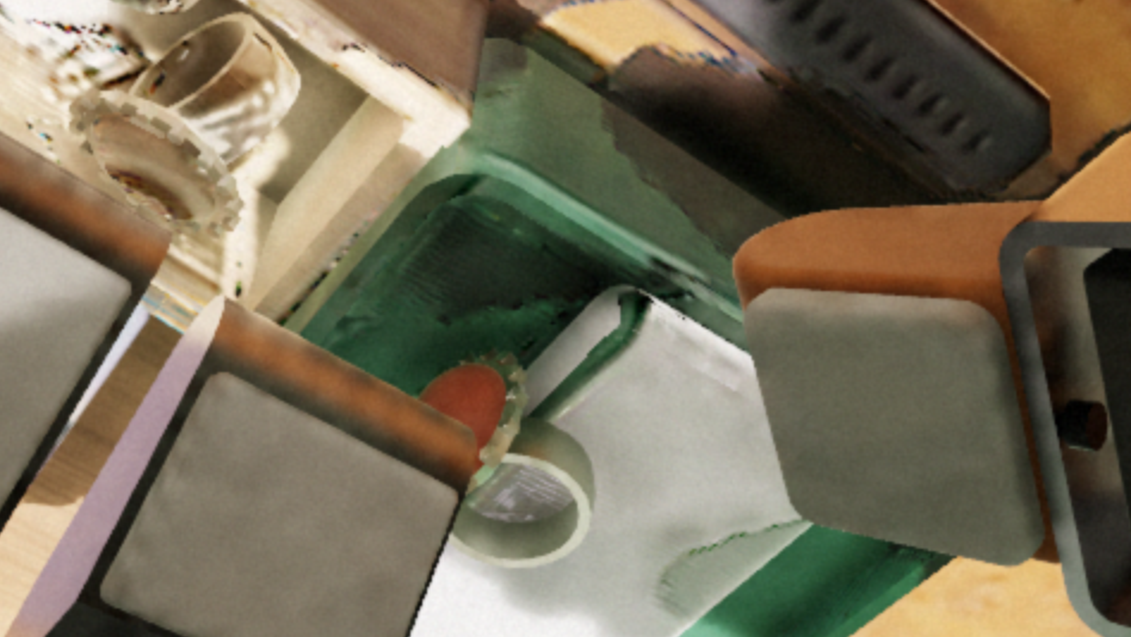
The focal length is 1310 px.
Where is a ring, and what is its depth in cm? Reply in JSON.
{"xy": [235, 65], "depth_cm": 16.6}
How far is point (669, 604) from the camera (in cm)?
19.1
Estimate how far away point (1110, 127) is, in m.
0.20
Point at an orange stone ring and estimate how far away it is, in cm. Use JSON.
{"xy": [456, 392], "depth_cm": 16.5}
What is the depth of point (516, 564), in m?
0.18
